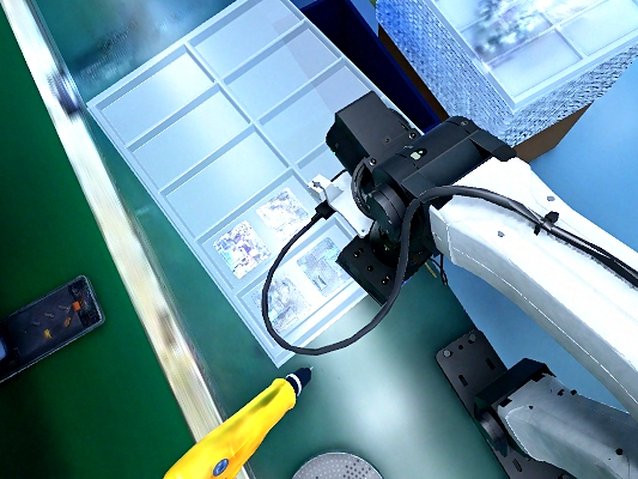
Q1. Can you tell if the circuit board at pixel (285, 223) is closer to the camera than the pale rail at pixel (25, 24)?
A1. Yes

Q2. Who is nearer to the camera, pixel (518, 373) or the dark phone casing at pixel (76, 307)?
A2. Pixel (518, 373)

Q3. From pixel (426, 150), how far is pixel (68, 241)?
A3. Roughly 0.600 m

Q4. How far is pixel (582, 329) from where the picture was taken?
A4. Roughly 0.209 m

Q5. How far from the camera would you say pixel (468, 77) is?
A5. Roughly 1.070 m

